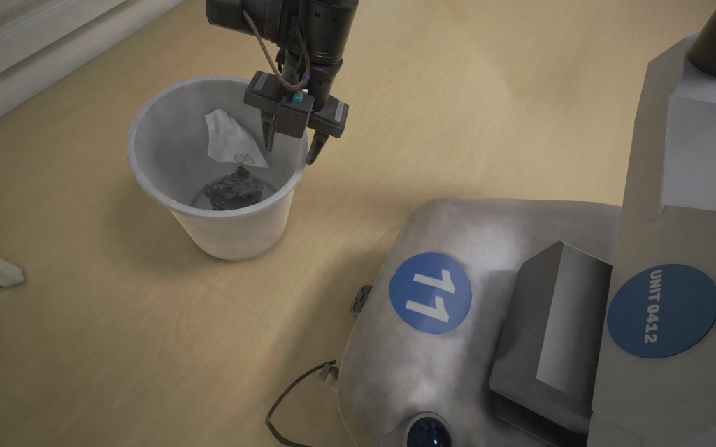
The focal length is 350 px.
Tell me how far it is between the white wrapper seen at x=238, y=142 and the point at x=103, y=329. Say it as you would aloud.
three hundred seventy millimetres
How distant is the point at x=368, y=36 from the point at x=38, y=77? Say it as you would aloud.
seven hundred fifty-two millimetres
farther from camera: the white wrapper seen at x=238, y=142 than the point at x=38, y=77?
no
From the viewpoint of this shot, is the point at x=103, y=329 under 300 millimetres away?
no
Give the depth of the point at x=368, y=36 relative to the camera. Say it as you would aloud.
nine hundred sixty-three millimetres
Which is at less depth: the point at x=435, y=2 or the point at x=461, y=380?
the point at x=461, y=380
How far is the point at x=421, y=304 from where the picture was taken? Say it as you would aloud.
three hundred ninety millimetres
